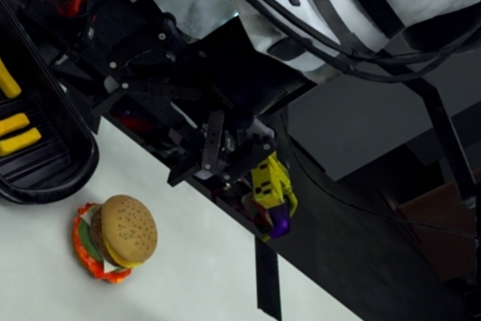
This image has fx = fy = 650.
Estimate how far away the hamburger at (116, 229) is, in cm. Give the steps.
Actual size ≈ 8.0 cm
Endpoints: (79, 261), (145, 206)
Size in the image = √((145 - 79)² + (261 - 206)²) = 86 px
Distance = focal length × actual size / size in the image = 650 × 8.0 / 86 = 60.5 cm
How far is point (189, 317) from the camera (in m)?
0.70
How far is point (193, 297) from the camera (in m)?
0.72
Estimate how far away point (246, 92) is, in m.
0.48
